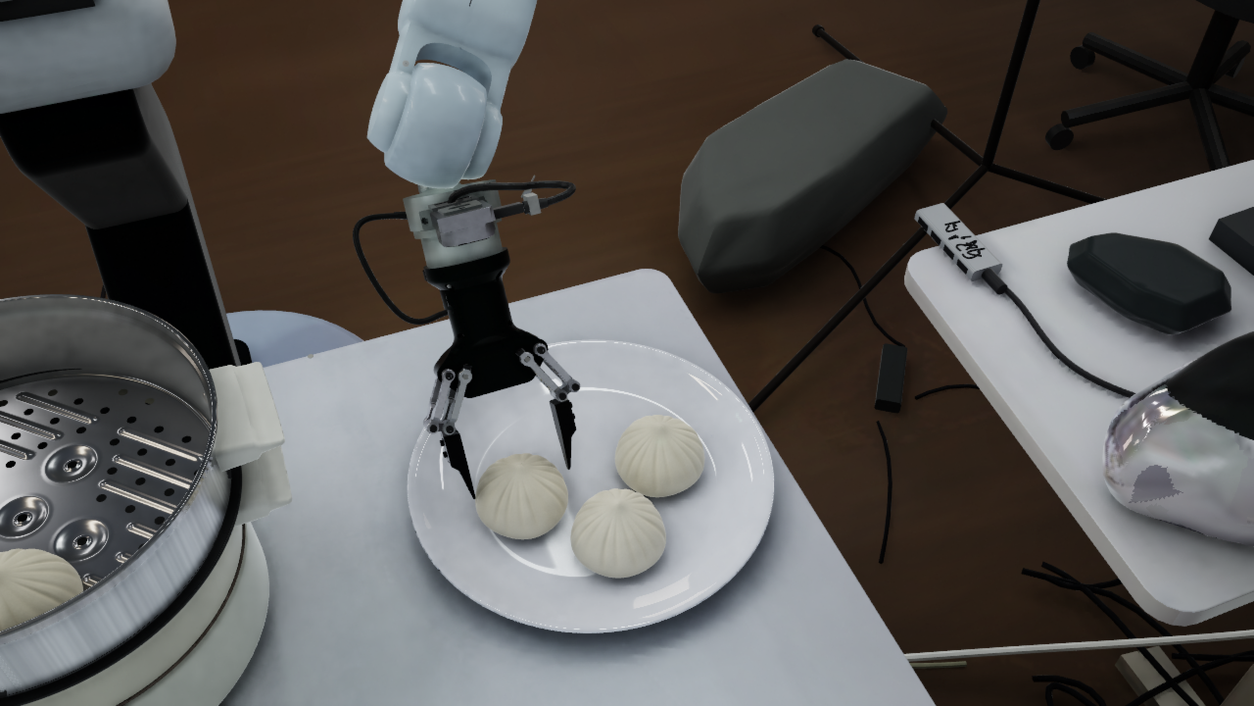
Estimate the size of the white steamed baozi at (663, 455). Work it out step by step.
Physical size ≈ 7.7 cm
Endpoints: (615, 455), (704, 455)
Apparent size = 704 - 615 = 89 px
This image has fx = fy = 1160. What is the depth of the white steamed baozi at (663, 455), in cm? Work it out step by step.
Distance = focal length * physical size / apparent size = 1160 * 7.7 / 89 = 100.4 cm
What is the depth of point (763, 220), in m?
2.15
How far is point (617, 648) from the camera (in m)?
0.90
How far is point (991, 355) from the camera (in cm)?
85.5
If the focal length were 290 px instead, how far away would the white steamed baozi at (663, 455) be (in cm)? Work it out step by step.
Distance = focal length * physical size / apparent size = 290 * 7.7 / 89 = 25.1 cm
